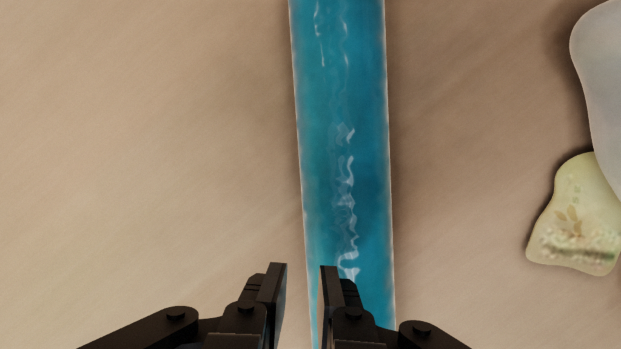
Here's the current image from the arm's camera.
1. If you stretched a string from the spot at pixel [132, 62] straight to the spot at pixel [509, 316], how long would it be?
10.3 in
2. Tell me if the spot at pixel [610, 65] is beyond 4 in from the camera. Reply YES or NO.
YES
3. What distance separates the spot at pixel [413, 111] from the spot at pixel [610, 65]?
3.5 in
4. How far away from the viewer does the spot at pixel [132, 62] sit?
8.1 in
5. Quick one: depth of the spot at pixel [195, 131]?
8.3 in
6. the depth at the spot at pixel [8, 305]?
8.9 in
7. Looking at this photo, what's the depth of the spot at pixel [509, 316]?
8.9 in
